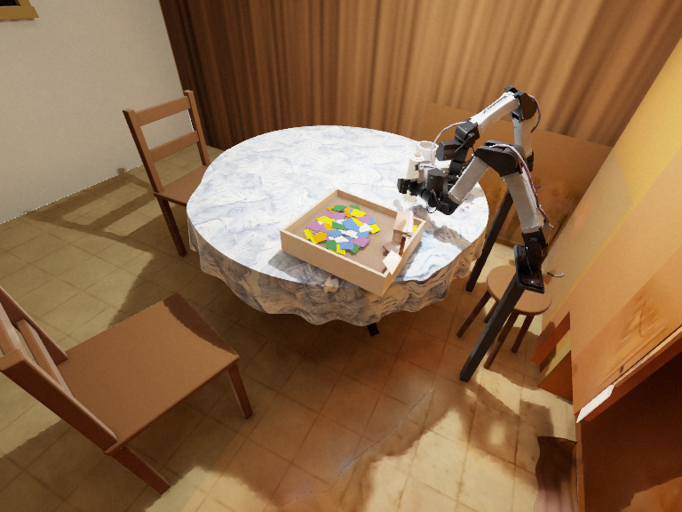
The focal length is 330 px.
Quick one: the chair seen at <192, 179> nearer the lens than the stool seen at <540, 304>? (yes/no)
No
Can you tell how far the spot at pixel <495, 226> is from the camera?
1.62 m
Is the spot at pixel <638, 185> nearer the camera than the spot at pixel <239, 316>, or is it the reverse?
The spot at pixel <638, 185>
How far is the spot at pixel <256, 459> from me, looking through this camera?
1.30 m
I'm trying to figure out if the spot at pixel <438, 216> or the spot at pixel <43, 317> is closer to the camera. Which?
The spot at pixel <438, 216>
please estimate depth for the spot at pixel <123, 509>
1.20 m
